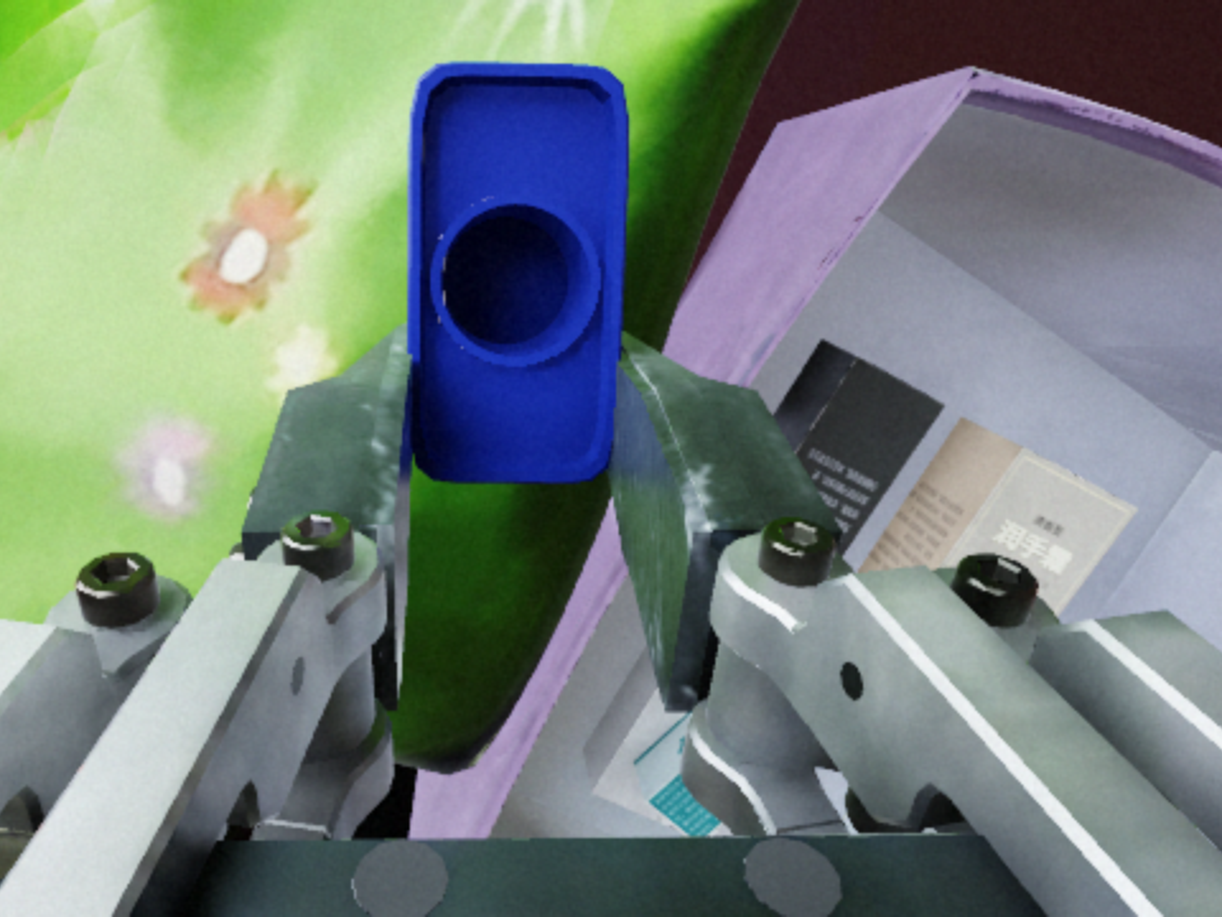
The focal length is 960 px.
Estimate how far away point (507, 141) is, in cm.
11.2
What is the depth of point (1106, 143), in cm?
22.5
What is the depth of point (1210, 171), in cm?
22.2
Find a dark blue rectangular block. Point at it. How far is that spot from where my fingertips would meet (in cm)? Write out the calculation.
Where the fingertips would meet: pixel (503, 344), depth ≈ 13.6 cm
Dark blue rectangular block: pixel (487, 199), depth ≈ 11.2 cm
Forward = object depth - fingertip depth = 11.2 - 13.6 = -2.4 cm
Right of the fingertips ≈ -0.3 cm
Down from the fingertips ≈ -1.4 cm
Distance = √(forward² + right² + down²) = √((-2.4)² + (-0.3)² + (-1.4)²) = 2.8 cm
